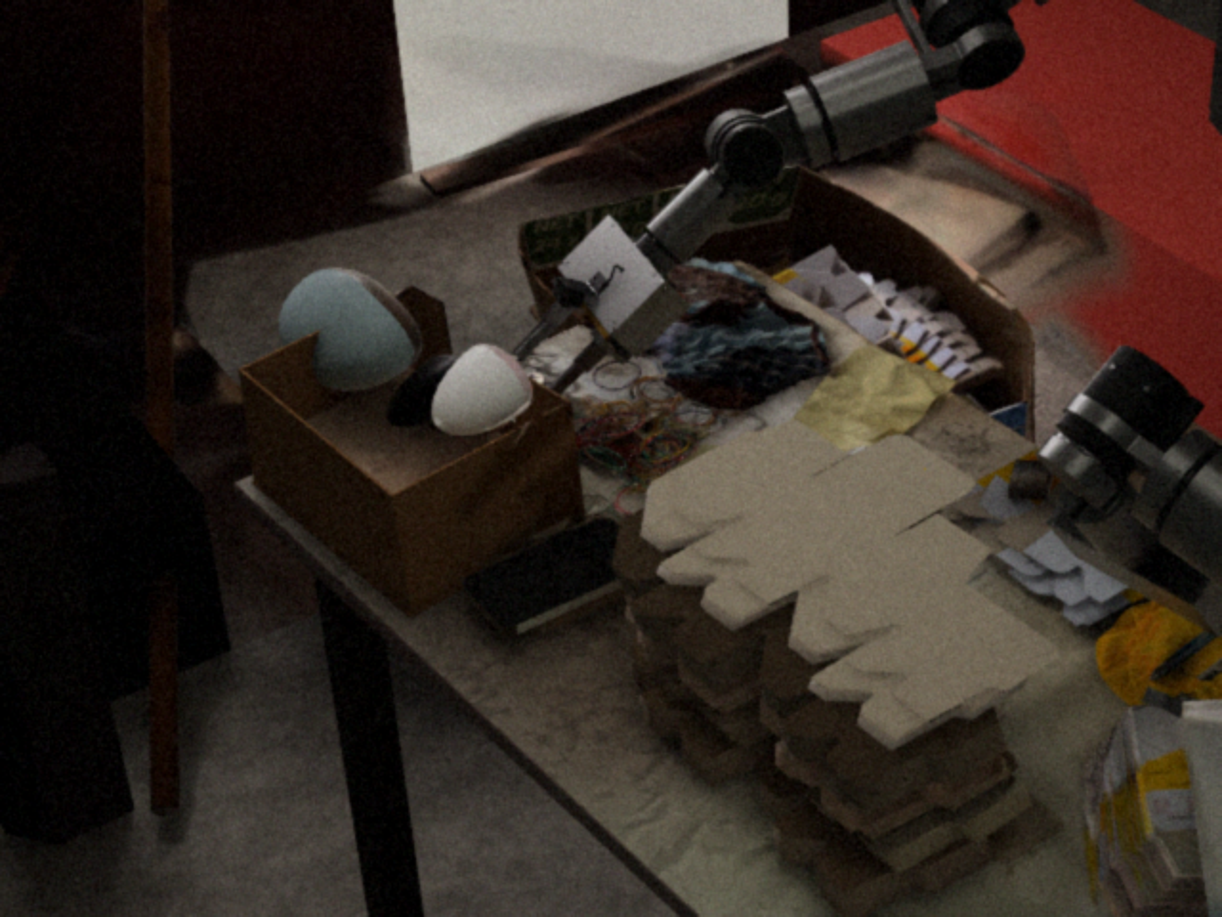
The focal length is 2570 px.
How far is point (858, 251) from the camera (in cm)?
326.0
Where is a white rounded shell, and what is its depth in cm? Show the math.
Position in the image: (499, 383)
Opposite edges: (444, 431), (515, 361)
Size in the image = sqrt((515 - 444)^2 + (431 - 361)^2) = 100 px
Physical size: about 9.1 cm
Depth = focal length * physical size / size in the image = 2570 * 9.1 / 100 = 233.9 cm
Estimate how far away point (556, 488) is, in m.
2.319
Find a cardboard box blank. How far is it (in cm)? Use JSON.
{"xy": [867, 518], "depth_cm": 210.8}
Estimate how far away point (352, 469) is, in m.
2.238
